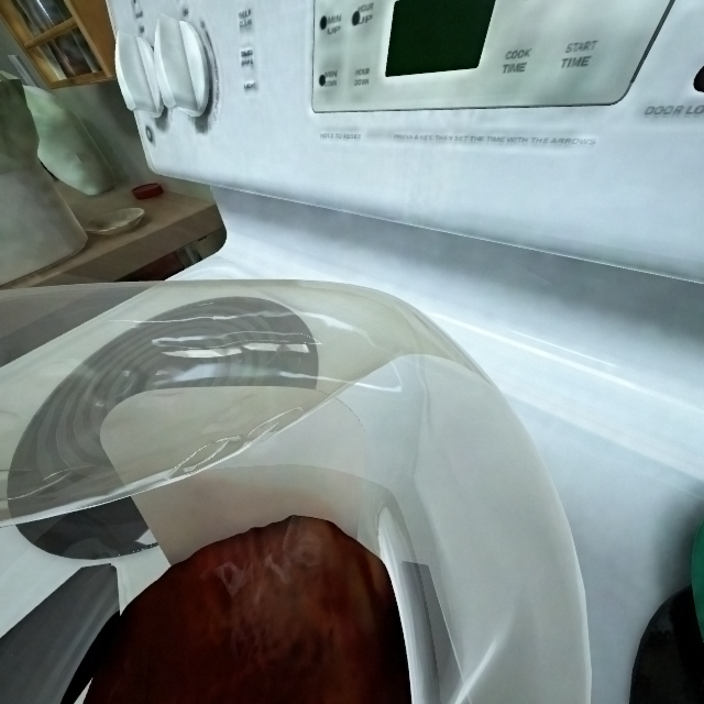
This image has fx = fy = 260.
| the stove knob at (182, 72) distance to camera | 7.4 inches |
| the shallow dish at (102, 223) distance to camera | 19.8 inches |
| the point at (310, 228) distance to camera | 10.9 inches |
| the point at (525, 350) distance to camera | 8.0 inches |
